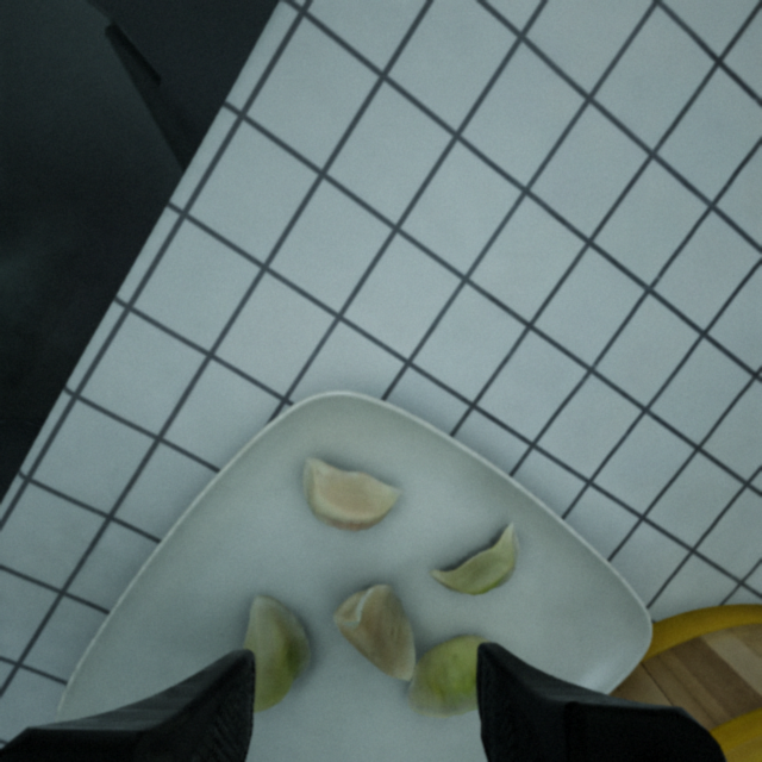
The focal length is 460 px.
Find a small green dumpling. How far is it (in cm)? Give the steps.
Position in the image: (486, 568)
Endpoints: (447, 589), (519, 546)
Size in pixels = √((519 - 447)² + (589 - 546)²) = 84 px
Real size ≈ 4.3 cm
Distance from the camera = focal length × real size / size in pixels = 460 × 4.3 / 84 = 23.5 cm
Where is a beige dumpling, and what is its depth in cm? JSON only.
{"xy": [393, 645], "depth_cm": 22.2}
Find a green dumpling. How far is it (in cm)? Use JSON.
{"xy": [274, 659], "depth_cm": 21.1}
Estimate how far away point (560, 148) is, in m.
0.21
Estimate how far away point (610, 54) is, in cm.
19.9
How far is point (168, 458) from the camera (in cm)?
21.8
